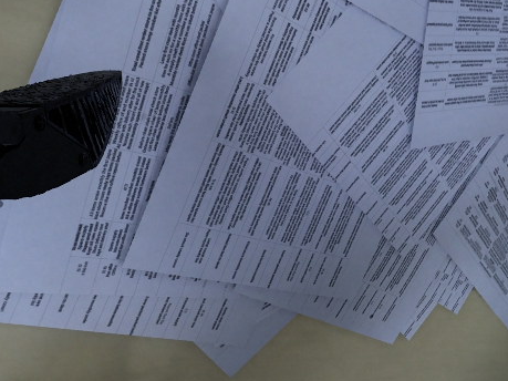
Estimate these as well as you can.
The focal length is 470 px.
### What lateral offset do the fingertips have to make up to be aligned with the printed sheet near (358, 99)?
0.111 m right, more or less.

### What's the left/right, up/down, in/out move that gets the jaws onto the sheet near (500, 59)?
The move is 0.237 m right, 0.026 m down and 0.244 m forward.

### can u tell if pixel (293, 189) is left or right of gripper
Should be right.

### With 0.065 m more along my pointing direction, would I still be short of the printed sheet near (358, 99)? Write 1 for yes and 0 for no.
1

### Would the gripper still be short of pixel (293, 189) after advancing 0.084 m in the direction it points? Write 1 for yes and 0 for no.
1

